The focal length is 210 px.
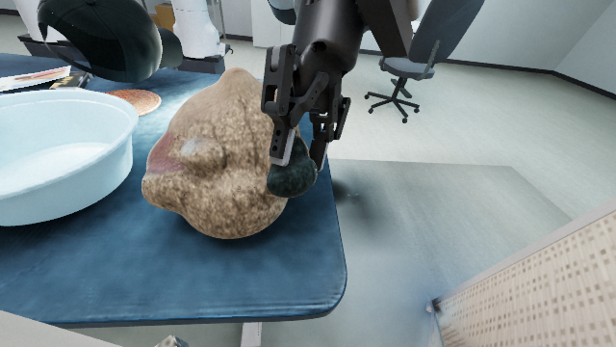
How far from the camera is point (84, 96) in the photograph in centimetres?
37.3

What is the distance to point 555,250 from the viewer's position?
1.617ft

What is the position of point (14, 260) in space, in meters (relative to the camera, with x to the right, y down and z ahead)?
(-0.349, 0.104, 0.253)

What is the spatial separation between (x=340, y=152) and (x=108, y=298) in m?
1.611

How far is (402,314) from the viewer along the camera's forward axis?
3.059ft

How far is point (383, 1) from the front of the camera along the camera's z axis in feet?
0.542

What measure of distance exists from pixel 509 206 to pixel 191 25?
6.970ft

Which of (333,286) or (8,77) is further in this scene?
(8,77)

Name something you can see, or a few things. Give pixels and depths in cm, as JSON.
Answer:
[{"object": "black cap", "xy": [138, 51], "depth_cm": 42.8}, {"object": "picture card", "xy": [35, 79], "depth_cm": 54.7}]

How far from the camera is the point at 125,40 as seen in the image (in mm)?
404

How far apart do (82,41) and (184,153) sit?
371 millimetres

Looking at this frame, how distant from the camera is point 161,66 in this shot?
1.713 feet

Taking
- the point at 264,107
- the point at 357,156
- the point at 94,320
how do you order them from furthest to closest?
the point at 357,156 > the point at 94,320 > the point at 264,107

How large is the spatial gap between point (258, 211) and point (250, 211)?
0.010 metres

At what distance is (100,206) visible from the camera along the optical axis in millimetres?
317

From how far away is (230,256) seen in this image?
0.285 meters

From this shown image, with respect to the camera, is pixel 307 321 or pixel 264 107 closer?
pixel 264 107

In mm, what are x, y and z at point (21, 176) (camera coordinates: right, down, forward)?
(-453, 5, 336)
